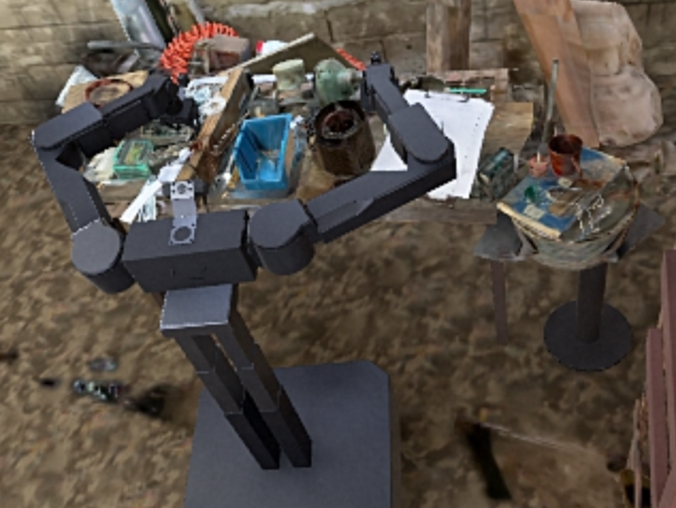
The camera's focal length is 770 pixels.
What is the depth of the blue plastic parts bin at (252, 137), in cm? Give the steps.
Actual size ≈ 17.6 cm
Edges: (232, 151), (294, 151)
Size in the image = 294 - 232 = 62 px
Distance from the camera = focal length * actual size / size in the image = 770 * 17.6 / 62 = 218.6 cm
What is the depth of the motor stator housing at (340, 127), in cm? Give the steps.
Actual size ≈ 21.3 cm
Edges: (333, 102), (353, 174)
Size in the image = sqrt((353 - 333)^2 + (174 - 102)^2) = 75 px
Distance from the camera = focal length * actual size / size in the image = 770 * 21.3 / 75 = 218.7 cm
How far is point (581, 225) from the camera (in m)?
1.879
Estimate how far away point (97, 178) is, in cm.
234.1
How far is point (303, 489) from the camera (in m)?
2.173
